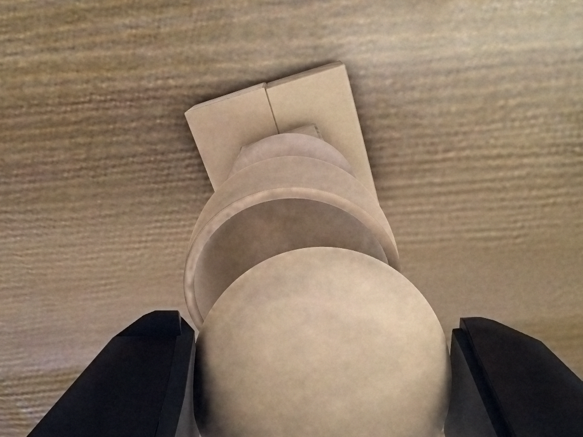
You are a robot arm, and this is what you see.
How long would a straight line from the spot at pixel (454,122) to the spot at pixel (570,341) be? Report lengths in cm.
12.6 cm

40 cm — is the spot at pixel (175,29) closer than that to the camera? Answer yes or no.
yes

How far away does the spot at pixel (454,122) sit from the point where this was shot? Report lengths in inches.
7.7 in

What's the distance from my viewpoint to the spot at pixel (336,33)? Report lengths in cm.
18.2 cm

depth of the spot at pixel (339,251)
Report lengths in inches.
3.1 in

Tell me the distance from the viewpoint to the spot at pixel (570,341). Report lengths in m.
0.236 m

